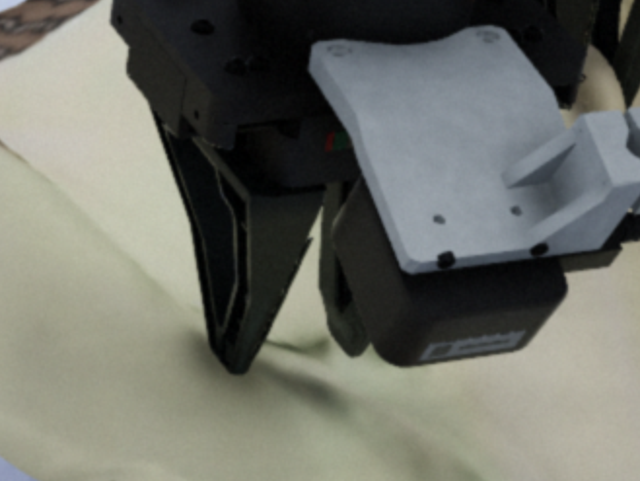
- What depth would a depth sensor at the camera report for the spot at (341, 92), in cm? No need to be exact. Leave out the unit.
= 73
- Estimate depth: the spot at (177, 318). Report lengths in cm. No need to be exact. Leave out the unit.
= 84
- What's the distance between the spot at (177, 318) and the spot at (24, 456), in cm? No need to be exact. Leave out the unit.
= 9
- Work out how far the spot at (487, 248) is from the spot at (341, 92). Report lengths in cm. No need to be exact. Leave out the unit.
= 5
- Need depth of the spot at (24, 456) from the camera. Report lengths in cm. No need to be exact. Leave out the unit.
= 76
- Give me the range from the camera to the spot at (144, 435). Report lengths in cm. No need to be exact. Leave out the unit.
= 78
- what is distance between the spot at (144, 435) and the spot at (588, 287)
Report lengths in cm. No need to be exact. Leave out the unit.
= 18
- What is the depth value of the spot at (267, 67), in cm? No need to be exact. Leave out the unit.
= 75
